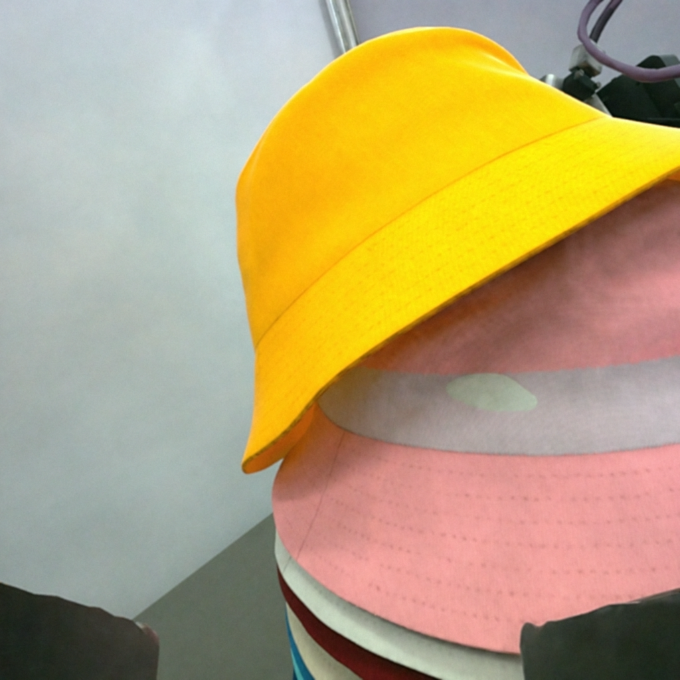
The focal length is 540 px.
Q1. what depth is the yellow hat at [465, 178] at
A1. 16.5cm

Q2. what depth is the surface at [400, 285] at
A2. 14.6cm

Q3. what depth is the surface at [349, 60] at
A3. 19.3cm

Q4. what depth is the surface at [507, 630] at
A4. 13.5cm

